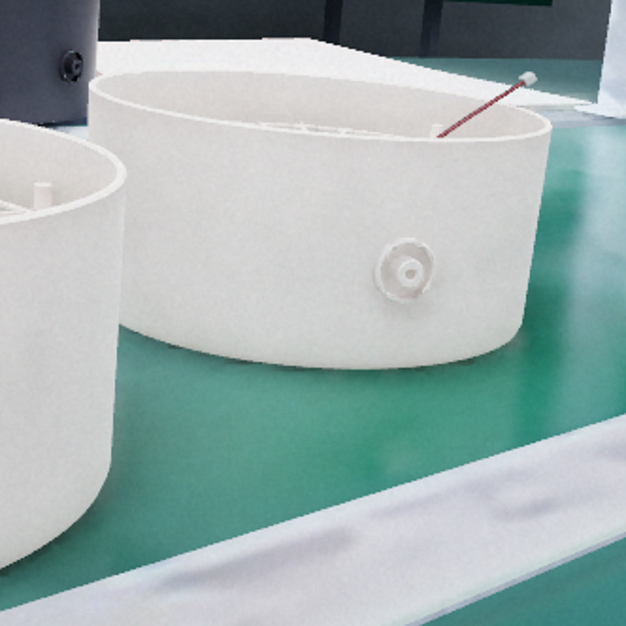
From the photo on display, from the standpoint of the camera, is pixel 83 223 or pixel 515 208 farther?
pixel 515 208

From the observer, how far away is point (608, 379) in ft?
1.187

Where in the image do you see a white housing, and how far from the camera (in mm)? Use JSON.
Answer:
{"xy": [229, 164], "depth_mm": 336}

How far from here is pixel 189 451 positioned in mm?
289

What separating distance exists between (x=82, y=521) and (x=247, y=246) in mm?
110

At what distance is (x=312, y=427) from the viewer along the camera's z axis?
309 millimetres

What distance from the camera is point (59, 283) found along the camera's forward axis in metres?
0.225

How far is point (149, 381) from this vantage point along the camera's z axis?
1.086 feet

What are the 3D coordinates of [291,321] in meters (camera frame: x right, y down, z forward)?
(-0.006, 0.002, 0.345)

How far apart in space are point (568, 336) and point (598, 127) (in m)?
0.544

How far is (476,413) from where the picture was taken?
0.327 metres

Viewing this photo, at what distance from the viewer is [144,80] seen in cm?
43.0

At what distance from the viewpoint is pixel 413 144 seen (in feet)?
1.096

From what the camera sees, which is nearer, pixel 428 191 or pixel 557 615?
pixel 557 615

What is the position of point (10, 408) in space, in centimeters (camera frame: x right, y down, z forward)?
(-5.1, 1.6, 22.1)

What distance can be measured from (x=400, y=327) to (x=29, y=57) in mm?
365

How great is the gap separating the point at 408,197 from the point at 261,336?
54mm

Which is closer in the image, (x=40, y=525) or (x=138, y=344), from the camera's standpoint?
(x=40, y=525)
